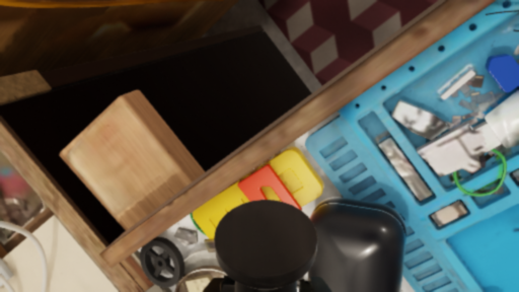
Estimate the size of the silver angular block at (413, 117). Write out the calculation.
Actual size ~ 2.7 cm
Edges: (394, 108), (442, 132)
Apparent size = sqrt((442 - 394)**2 + (132 - 108)**2) = 54 px
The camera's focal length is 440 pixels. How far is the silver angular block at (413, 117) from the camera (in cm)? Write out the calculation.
Distance from the camera = focal length * actual size / apparent size = 440 * 2.7 / 54 = 22.0 cm
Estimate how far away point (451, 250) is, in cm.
23.6
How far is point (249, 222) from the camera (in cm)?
7.4
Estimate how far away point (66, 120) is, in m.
0.347
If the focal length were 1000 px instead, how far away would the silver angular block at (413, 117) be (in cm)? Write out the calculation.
Distance from the camera = focal length * actual size / apparent size = 1000 * 2.7 / 54 = 50.0 cm
